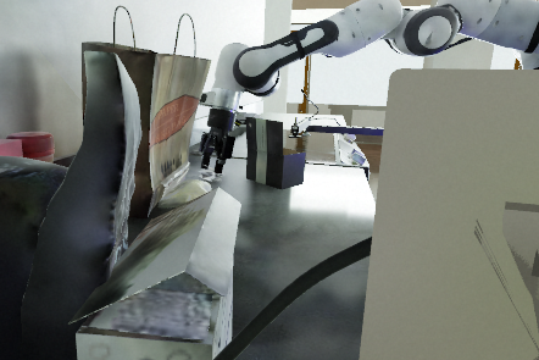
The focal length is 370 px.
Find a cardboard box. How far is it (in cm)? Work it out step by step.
Position in the image: (267, 134)
Edges: (275, 120), (276, 187)
Size in the image = √((276 - 275)² + (187 - 120)²) = 67 px
True size ≈ 16.7 cm
Depth = focal length · true size / size in the image = 370 · 16.7 / 67 = 92.2 cm
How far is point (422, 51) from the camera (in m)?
0.82
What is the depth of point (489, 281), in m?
0.07
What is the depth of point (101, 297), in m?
0.19
